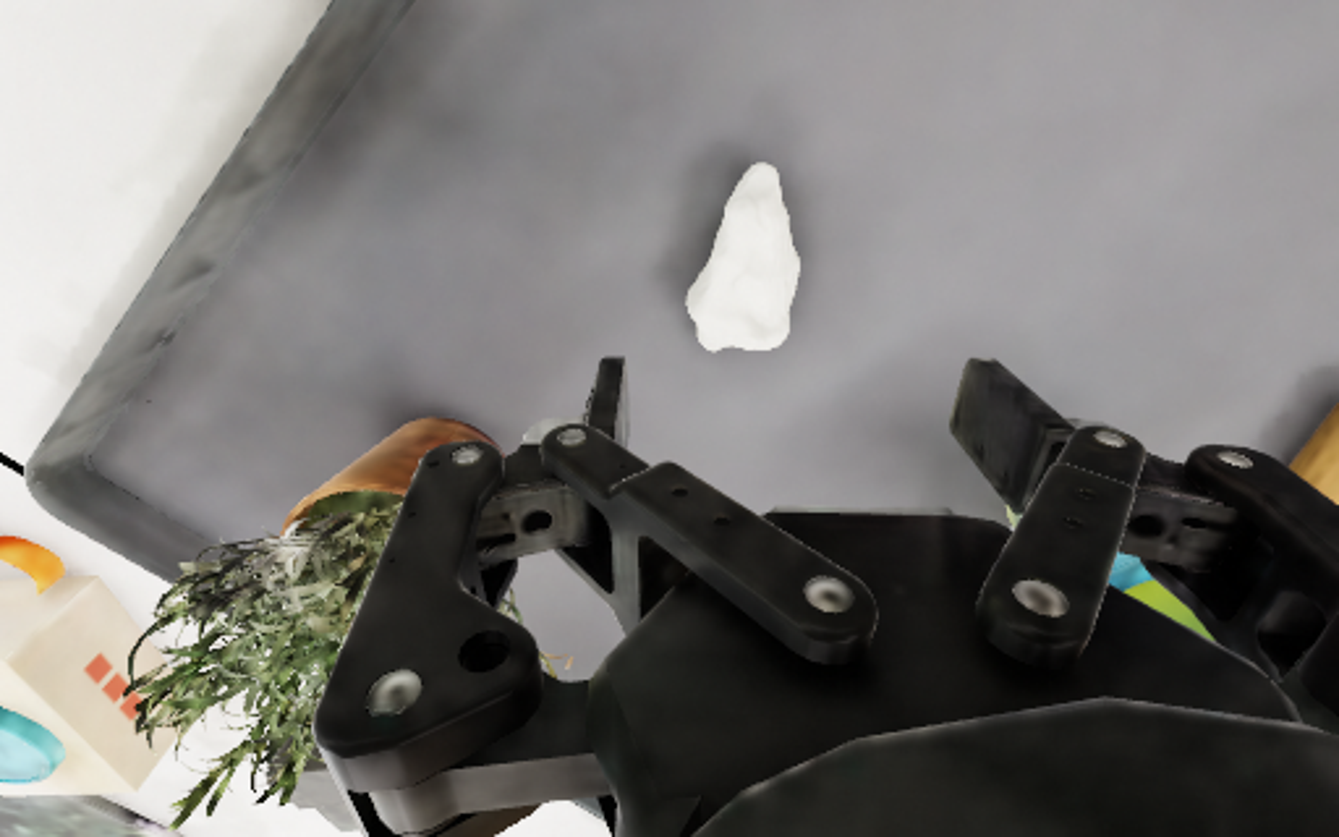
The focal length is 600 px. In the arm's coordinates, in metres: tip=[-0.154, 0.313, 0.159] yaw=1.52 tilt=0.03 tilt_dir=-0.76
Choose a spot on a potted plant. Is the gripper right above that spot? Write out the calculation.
Potted plant: pixel (364, 506)
Going straight down, the gripper lands at: (759, 290)
Gap right in the picture ≈ -0.151 m
Gap up in the picture ≈ -0.076 m
Picture right, in the arm's axes = (cos(yaw), sin(yaw)) = (cos(1.52), sin(1.52)) = (0.051, 0.999)
Picture up, in the arm's axes = (-sin(yaw), cos(yaw)) = (-0.999, 0.051)
Move = gap right · picture right + gap up · picture up = -0.151 · (0.051, 0.999) + (-0.076) · (-0.999, 0.051) = (0.068, -0.155) m
New position = tip + move = (-0.154, 0.313) + (0.068, -0.155) = (-0.086, 0.158) m
Distance to move = √(0.068² + (-0.155)²) = 0.169 m
Lined up (within 0.02 m)? 0.169 ≥ 0.02, so no
